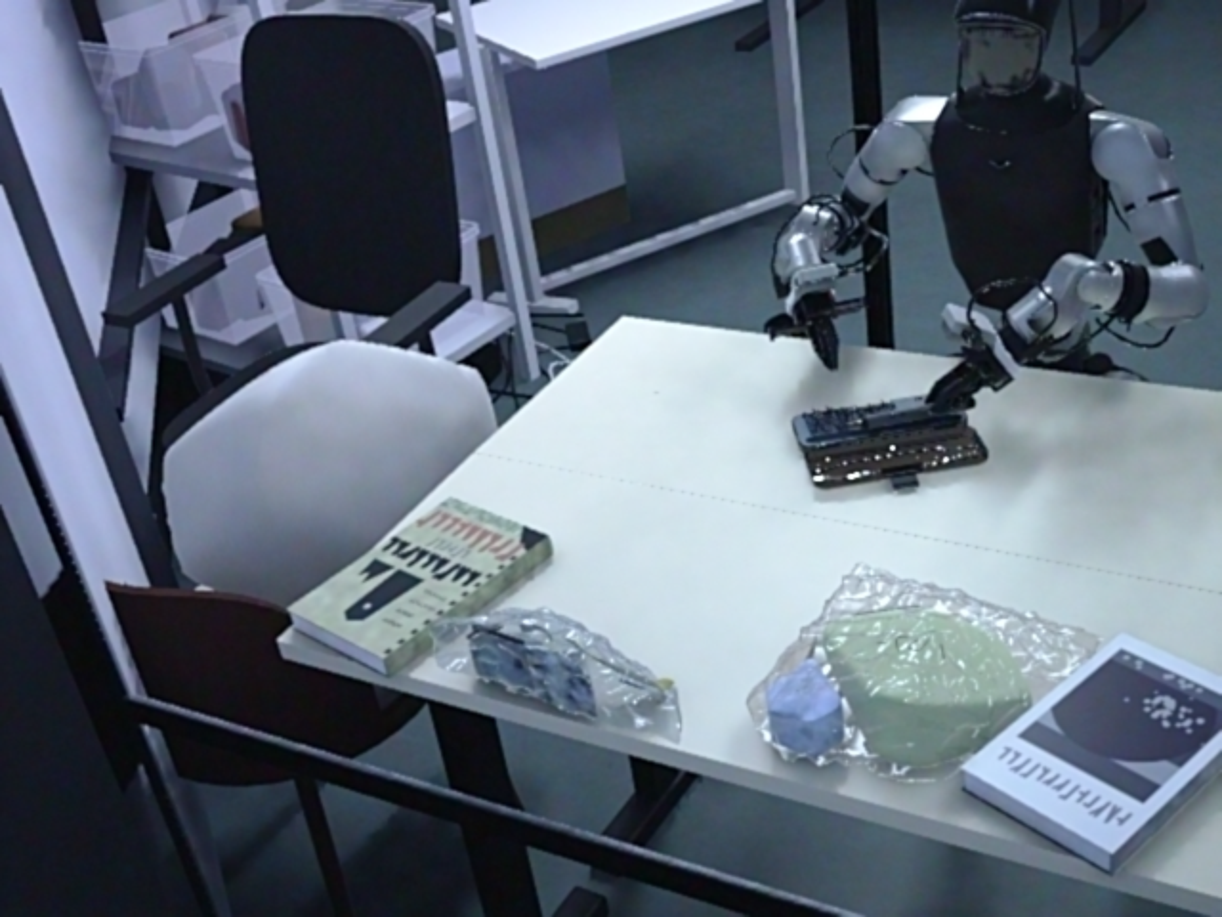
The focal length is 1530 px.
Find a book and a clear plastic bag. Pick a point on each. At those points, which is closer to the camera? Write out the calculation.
Book: at (1137, 753), depth ≈ 132.1 cm
Clear plastic bag: at (564, 646), depth ≈ 146.9 cm
Depths: 132.1 < 146.9
Closer to the camera: book
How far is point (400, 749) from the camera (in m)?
2.694
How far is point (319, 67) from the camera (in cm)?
274.4
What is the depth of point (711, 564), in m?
1.695
